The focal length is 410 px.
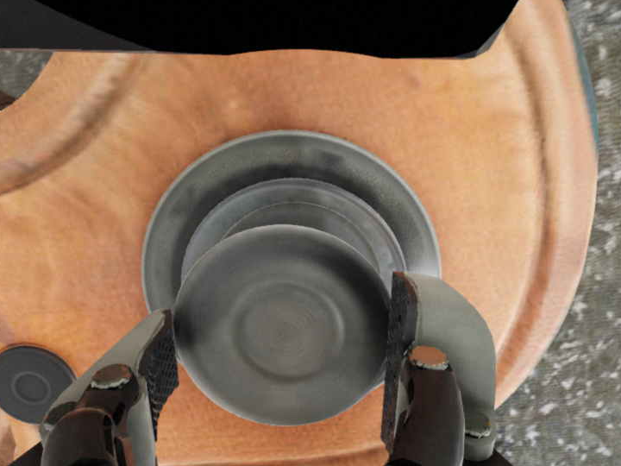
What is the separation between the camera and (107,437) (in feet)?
0.219

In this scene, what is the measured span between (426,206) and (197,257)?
102 millimetres

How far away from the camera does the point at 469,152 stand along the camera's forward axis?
170 mm

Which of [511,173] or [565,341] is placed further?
[565,341]

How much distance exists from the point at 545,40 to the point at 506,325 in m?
0.124

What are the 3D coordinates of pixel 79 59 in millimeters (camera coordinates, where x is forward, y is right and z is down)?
(162, -92, -69)

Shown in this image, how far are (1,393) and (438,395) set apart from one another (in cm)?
22.3

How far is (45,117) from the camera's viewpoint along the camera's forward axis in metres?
0.168

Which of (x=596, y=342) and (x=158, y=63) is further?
(x=596, y=342)

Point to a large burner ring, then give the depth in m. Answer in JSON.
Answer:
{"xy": [296, 159], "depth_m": 0.168}

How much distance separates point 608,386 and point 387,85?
0.243 metres

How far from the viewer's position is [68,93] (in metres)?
0.166

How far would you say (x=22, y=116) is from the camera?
0.168 m

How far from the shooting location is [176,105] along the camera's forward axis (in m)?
0.166

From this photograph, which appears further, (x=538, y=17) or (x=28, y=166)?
(x=28, y=166)

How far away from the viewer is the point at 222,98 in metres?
0.166

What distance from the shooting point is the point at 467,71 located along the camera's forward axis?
0.531 feet

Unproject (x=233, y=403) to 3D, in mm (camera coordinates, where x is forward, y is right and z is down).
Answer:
(144, -27, 61)
